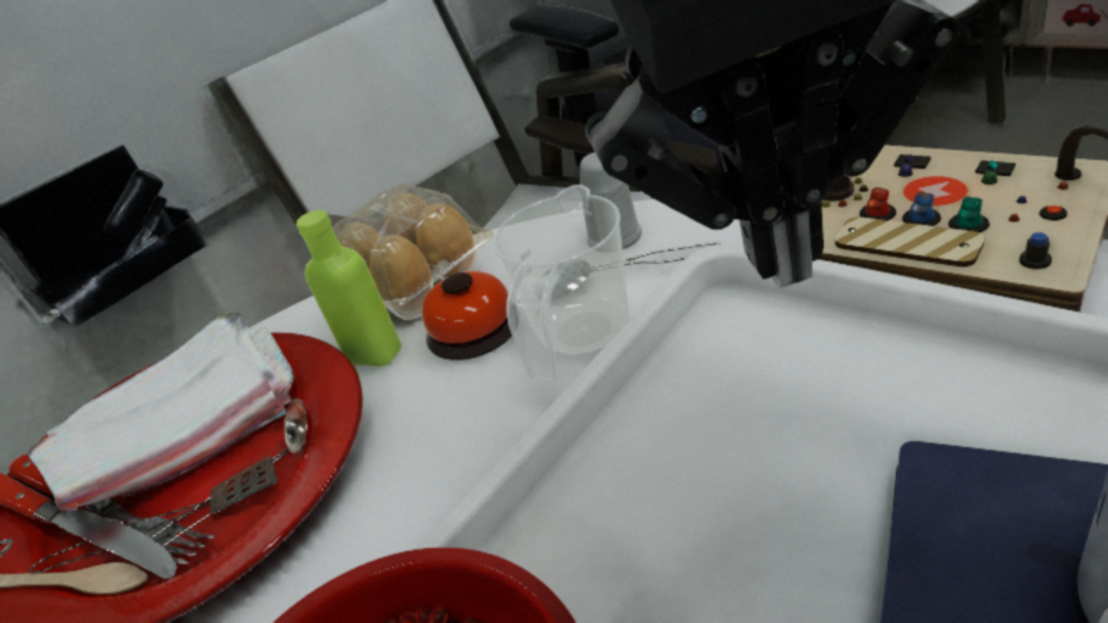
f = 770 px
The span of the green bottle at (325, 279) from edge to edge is 4.3cm.
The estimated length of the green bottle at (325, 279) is 12.2cm.
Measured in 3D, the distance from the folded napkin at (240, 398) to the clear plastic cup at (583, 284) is 24.8cm.
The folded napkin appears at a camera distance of 52.0cm.
